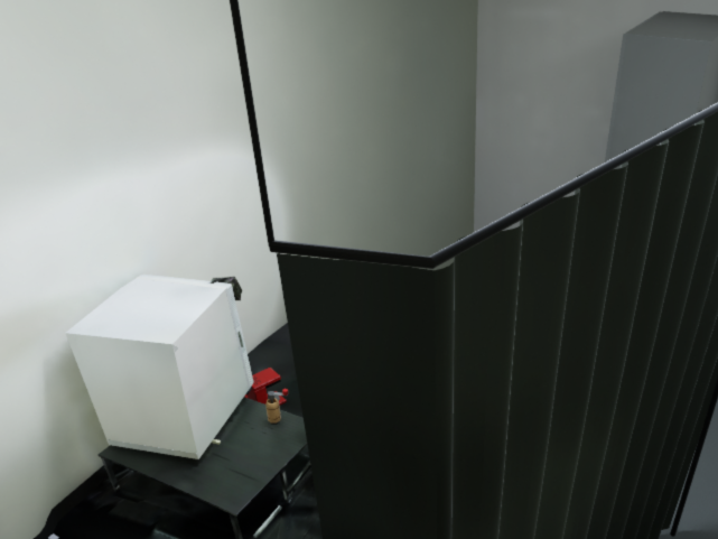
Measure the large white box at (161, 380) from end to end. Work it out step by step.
Actual span ≈ 63.2 cm
Edge pixels: (149, 274), (170, 454)
Apparent span = √((170 − 149)² + (454 − 274)²) = 181 px
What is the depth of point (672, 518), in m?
3.237
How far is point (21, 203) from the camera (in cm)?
194.6
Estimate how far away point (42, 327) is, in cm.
209.9
